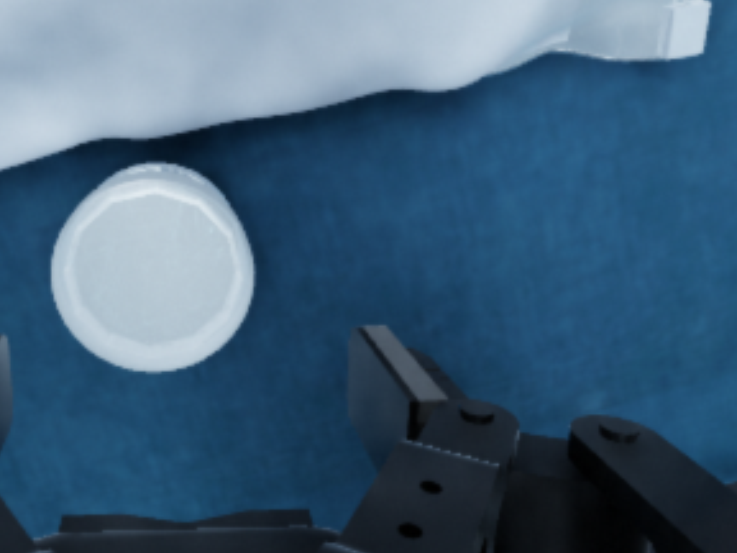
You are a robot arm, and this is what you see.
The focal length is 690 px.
Prompt: Could you estimate how far the spot at pixel (70, 541) is from the camera?
Response: The camera is 7.6 cm from the spot at pixel (70, 541).

Prompt: The spot at pixel (658, 375) nearer to the lens than the spot at pixel (438, 152)? Return a boolean.
Response: false

Prompt: I'd like the distance from the camera to the spot at pixel (495, 193).
Response: Close to 23.5 cm.

Prompt: Is it more than 14 cm from the camera to the spot at pixel (239, 142)? Return a boolean.
Response: true

Prompt: Depth reading at the spot at pixel (651, 410)?
Response: That's 27.4 cm.

